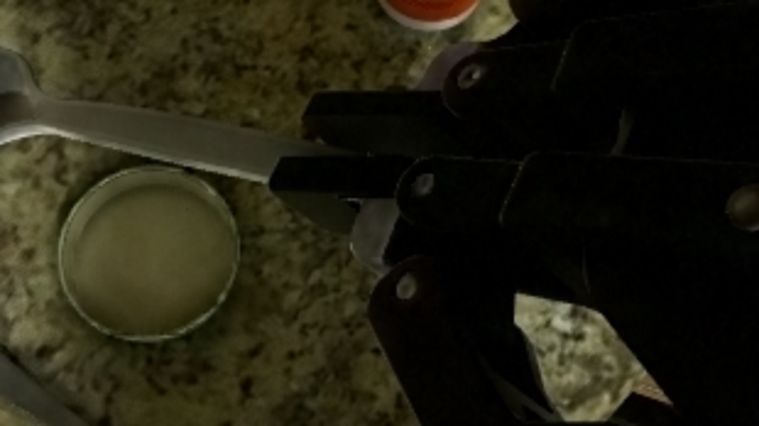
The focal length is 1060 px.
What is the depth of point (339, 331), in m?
0.437
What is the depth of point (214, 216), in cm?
45.3
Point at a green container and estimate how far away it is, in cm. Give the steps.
Location: (155, 272)
Edge pixels: (107, 335), (188, 174)
Size in pixels = sqrt((188 - 107)^2 + (335 - 174)^2) = 180 px
Real size: about 7.5 cm
Distance from the camera = focal length * real size / size in pixels = 1060 * 7.5 / 180 = 44.2 cm
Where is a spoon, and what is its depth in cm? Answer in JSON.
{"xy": [214, 145], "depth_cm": 23.0}
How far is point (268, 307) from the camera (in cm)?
44.2
